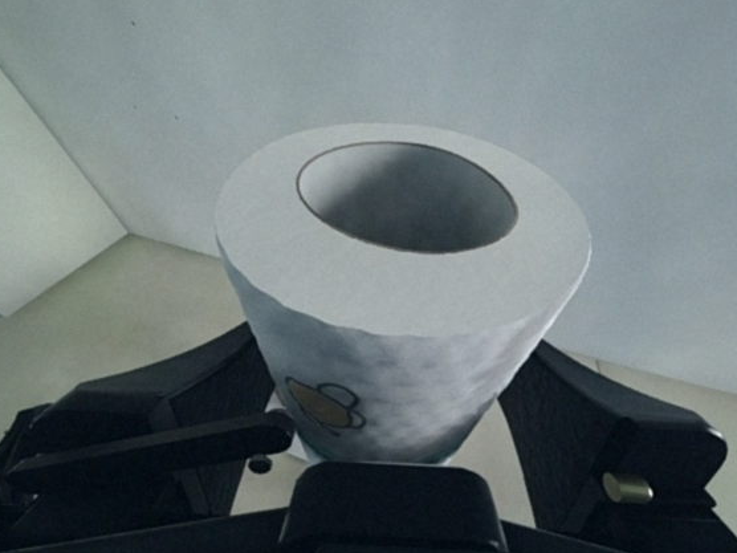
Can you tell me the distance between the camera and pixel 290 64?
431 mm

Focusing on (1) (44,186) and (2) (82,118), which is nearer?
(2) (82,118)

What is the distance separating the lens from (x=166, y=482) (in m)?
0.062

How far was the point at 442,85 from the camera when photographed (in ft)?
1.252

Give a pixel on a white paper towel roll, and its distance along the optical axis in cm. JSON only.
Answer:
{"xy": [371, 277], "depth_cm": 4.3}

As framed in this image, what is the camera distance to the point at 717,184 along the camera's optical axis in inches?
13.86

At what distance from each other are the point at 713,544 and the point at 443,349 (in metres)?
0.067

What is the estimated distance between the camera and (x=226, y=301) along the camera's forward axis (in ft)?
2.561

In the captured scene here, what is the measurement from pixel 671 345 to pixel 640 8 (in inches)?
24.50

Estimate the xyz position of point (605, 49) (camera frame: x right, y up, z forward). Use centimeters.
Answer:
(26.8, 25.5, 30.4)

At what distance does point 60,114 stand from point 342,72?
69.3 cm

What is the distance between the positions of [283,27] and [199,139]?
0.975ft

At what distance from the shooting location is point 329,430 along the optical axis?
67 mm

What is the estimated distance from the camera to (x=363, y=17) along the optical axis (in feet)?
1.184

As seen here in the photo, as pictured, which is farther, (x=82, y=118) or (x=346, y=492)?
(x=82, y=118)

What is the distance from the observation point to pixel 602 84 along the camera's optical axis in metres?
0.324

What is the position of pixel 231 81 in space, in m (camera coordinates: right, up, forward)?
(-0.221, 0.318, 0.482)
